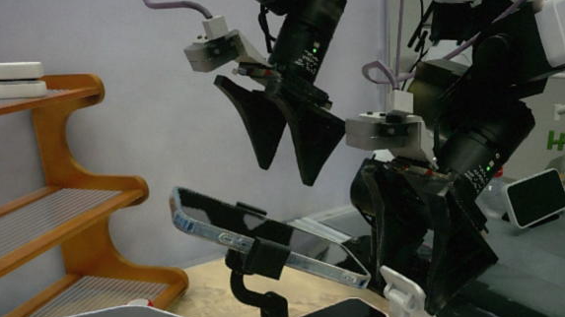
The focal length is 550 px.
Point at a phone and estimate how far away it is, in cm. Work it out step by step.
Location: (545, 188)
Edge pixels: (527, 177), (542, 219)
Apparent span = √((542 - 527)² + (219 - 177)²) = 45 px
Actual span ≈ 7.8 cm
Distance = focal length · actual span / apparent span = 550 · 7.8 / 45 = 95.3 cm
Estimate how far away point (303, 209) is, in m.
1.06
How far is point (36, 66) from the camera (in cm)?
60.2
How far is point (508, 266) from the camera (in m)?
0.81
